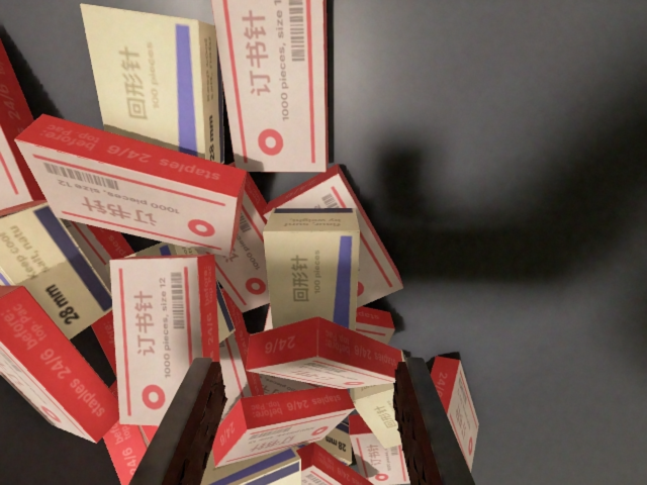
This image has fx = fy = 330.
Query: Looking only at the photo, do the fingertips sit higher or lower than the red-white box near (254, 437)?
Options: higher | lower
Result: higher
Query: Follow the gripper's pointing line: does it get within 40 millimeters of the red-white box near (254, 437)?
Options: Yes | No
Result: No
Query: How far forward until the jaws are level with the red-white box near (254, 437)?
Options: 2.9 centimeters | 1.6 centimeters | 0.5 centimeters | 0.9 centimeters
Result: 2.9 centimeters
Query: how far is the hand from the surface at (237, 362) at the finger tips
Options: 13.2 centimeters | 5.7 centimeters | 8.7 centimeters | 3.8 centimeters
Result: 8.7 centimeters
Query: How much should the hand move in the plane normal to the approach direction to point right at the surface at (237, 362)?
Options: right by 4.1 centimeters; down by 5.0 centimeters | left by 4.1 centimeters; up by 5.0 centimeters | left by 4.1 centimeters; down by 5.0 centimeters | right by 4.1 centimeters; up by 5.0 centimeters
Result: left by 4.1 centimeters; down by 5.0 centimeters
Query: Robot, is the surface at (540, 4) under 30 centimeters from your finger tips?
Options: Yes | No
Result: Yes
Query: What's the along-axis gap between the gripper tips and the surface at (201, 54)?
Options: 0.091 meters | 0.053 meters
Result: 0.053 meters
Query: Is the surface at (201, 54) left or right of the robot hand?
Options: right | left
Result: left
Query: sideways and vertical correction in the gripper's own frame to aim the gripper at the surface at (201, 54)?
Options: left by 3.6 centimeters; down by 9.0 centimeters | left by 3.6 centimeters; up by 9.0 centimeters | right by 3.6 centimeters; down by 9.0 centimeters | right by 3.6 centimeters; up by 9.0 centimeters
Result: left by 3.6 centimeters; up by 9.0 centimeters
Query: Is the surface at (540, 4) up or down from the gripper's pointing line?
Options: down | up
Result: up
